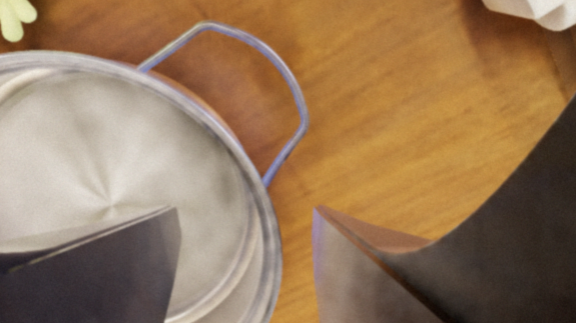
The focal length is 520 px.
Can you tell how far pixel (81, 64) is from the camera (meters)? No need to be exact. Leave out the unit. 0.11
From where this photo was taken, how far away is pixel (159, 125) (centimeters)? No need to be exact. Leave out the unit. 14
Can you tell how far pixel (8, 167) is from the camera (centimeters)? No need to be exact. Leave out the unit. 15
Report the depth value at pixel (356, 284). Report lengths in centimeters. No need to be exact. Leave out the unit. 7
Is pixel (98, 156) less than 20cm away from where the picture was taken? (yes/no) Yes
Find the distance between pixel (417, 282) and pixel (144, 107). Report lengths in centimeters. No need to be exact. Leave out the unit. 11
